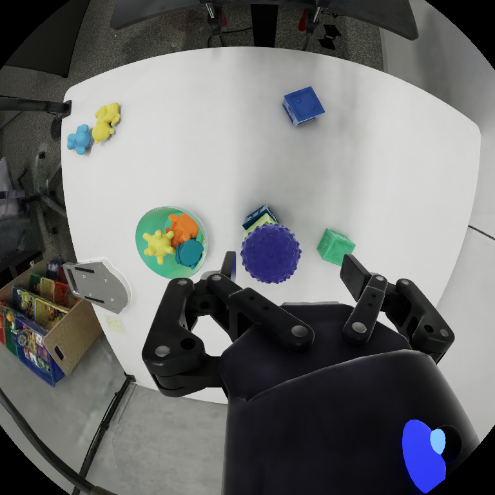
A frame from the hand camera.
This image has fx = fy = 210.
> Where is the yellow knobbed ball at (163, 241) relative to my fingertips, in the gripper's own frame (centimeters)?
left: 20.0, down: 6.6, forward: 19.8
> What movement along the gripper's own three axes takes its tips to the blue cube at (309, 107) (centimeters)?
right: 6.7, up: 17.8, forward: 21.0
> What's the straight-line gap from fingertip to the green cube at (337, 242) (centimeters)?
25.7
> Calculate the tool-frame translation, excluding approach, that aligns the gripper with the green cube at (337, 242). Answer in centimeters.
right: 13.7, down: 6.9
